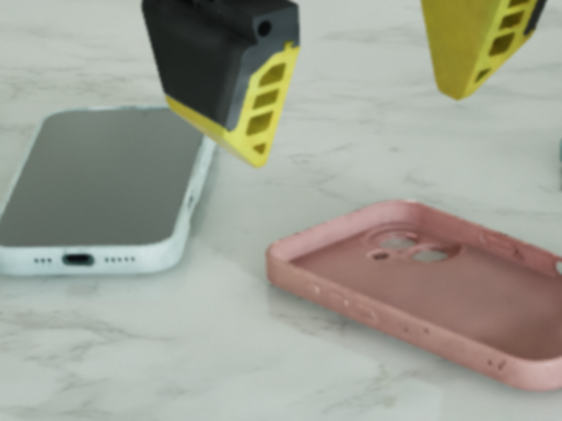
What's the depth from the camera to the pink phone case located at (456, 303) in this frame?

1146mm.

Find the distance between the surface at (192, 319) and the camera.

1154mm.

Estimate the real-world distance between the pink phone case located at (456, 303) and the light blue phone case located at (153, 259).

121mm.

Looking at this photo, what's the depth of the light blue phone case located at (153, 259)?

1194mm.

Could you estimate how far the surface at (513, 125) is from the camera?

1319mm.

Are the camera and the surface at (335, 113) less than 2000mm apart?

Yep.

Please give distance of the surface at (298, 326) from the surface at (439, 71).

123mm.

